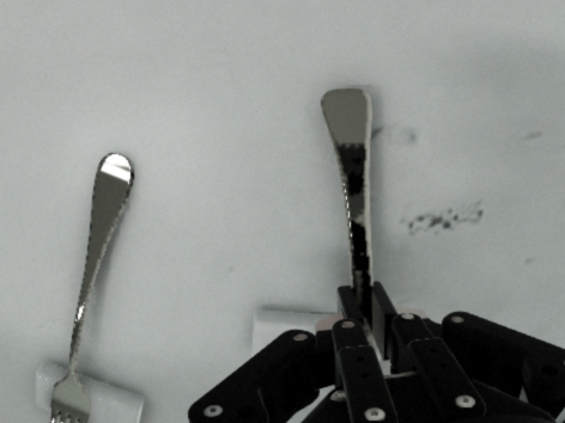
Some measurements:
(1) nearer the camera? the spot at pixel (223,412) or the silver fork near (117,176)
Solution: the spot at pixel (223,412)
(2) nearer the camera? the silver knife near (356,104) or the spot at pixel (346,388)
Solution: the spot at pixel (346,388)
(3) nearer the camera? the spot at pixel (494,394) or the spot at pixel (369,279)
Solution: the spot at pixel (494,394)
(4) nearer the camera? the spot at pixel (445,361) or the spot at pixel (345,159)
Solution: the spot at pixel (445,361)
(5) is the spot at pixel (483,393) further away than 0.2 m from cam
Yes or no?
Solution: no
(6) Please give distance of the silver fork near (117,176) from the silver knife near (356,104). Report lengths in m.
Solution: 0.120 m
